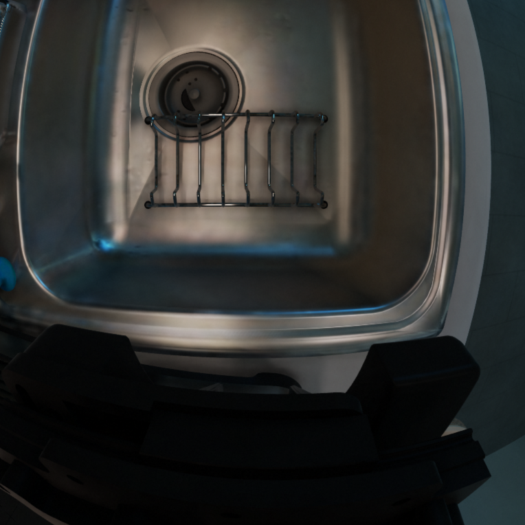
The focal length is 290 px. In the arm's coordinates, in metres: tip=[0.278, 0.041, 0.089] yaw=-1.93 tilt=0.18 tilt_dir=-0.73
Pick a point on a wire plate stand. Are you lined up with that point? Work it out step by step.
Wire plate stand: at (147, 121)
Where the gripper would land: (252, 329)
Offset right in the image ≈ -0.121 m
Offset up in the image ≈ 0.183 m
Image right, in the arm's axes = (cos(yaw), sin(yaw)) = (cos(-1.93), sin(-1.93)) = (-0.352, -0.936)
Image up, in the arm's axes = (-sin(yaw), cos(yaw)) = (0.936, -0.352)
Move = offset right · image right + offset up · image up = -0.121 · (-0.352, -0.936) + 0.183 · (0.936, -0.352) = (0.214, 0.049) m
Goal = tip + move = (0.278, 0.041) + (0.214, 0.049) = (0.492, 0.090) m
Length of the move = √(0.214² + 0.049²) = 0.220 m
Lined up (within 0.02 m)? 0.220 ≥ 0.02, so no
